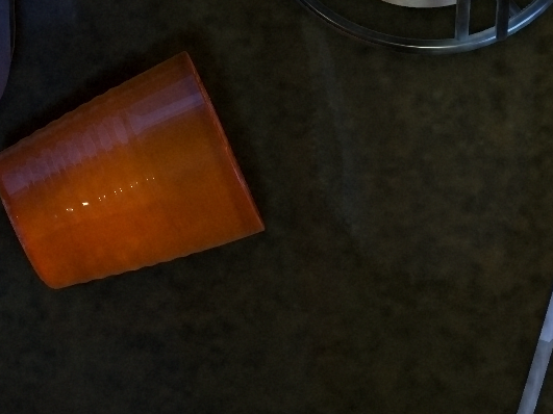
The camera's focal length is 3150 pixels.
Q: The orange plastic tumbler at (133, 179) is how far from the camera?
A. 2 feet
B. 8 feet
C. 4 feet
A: C
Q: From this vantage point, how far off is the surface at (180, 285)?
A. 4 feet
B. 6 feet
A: A
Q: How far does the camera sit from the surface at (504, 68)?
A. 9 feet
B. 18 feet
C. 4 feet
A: C
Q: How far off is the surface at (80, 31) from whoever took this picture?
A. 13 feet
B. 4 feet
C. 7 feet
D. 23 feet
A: B
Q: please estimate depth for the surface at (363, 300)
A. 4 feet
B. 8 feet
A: A
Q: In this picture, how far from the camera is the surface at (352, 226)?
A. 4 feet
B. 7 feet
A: A
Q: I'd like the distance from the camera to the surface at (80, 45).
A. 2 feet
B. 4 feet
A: B
